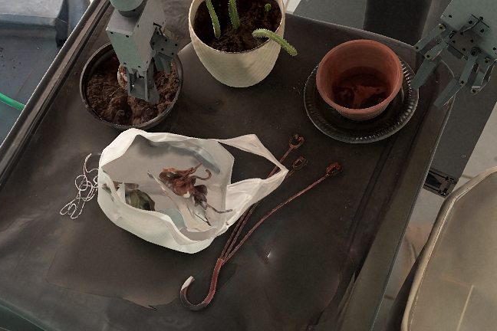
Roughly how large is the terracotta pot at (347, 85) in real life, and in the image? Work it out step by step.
True span ≈ 13.1 cm
Edge pixels: (334, 107), (385, 45)
Span in pixels = sqrt((385 - 334)^2 + (107 - 45)^2) = 80 px
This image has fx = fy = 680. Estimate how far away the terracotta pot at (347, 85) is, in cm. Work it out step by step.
Distance = focal length * true span / span in pixels = 680 * 13.1 / 80 = 111.3 cm
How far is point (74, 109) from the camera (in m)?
1.193
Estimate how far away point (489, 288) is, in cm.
104.8
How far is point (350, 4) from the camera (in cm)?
183.1
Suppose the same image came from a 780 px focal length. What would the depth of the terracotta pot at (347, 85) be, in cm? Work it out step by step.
Distance = focal length * true span / span in pixels = 780 * 13.1 / 80 = 127.7 cm
